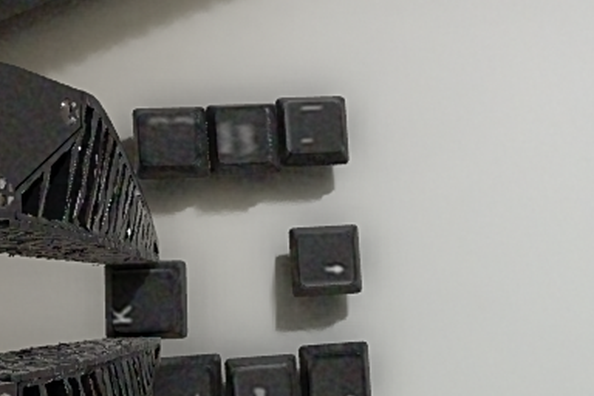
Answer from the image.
The real width of the arrow keycap at (333,251) is roughly 2cm.
The span of the black keycap at (246,147) from edge to edge is 2cm.
Going straight from the arrow keycap at (333,251) to the black keycap at (246,147) covers 3cm.
